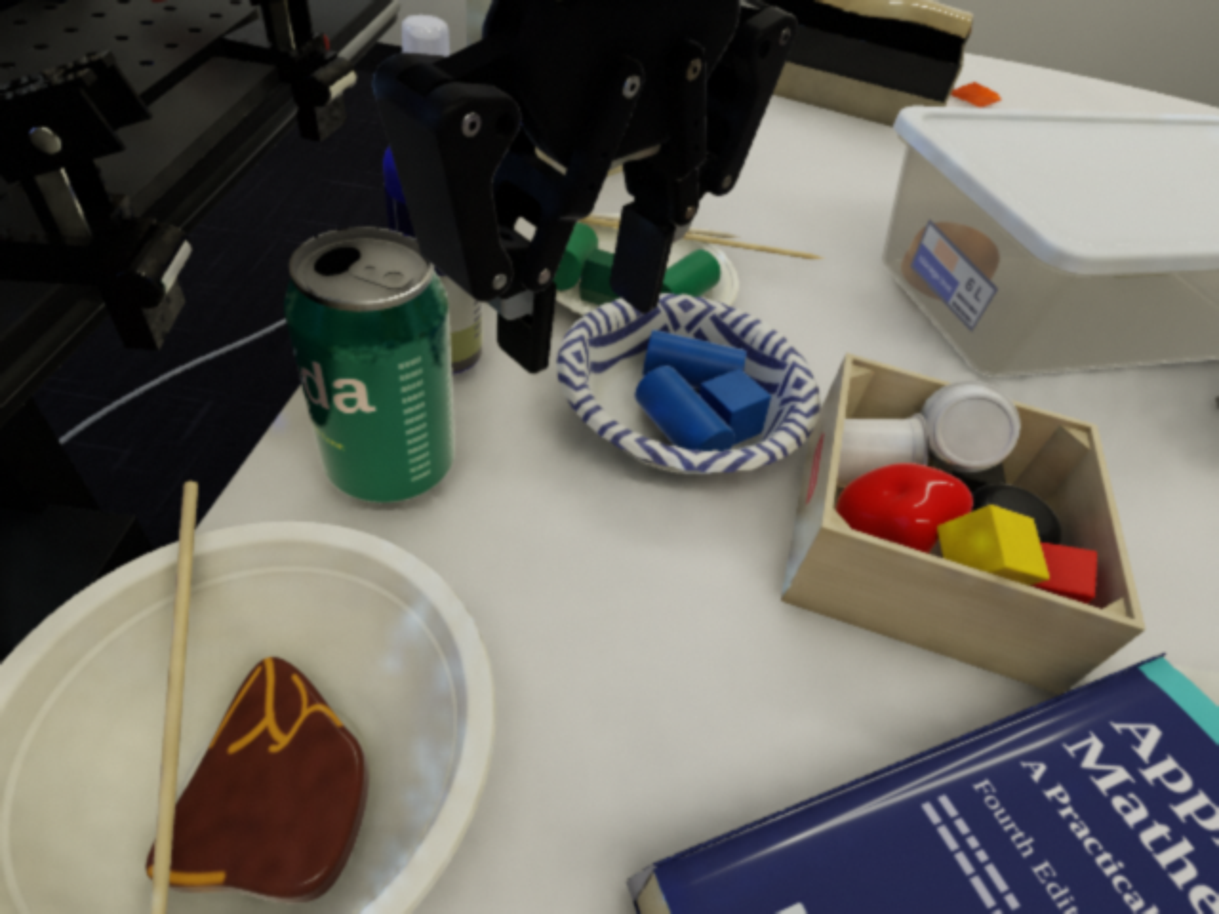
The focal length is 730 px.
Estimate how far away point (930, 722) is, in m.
0.319
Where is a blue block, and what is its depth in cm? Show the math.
Pixel: (730, 402)
Edges: (721, 375), (761, 433)
Apparent size = √((761 − 721)² + (433 − 375)²) = 70 px
Real size ≈ 4.1 cm
Distance from the camera = focal length × real size ÷ apparent size = 730 × 4.1 ÷ 70 = 42.8 cm
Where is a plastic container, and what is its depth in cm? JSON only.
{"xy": [987, 265], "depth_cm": 46.2}
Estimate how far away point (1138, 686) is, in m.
0.291
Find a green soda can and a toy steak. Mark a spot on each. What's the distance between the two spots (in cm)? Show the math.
Green soda can: at (404, 448), depth ≈ 32.8 cm
Toy steak: at (261, 774), depth ≈ 24.8 cm
Difference across the image ≈ 11.5 cm
Depth difference = 32.8 − 24.8 = 8.0 cm
Total distance = √(difference across the image² + depth difference²) = √(11.5² + 8.0²) = 14.0 cm
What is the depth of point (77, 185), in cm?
25.8
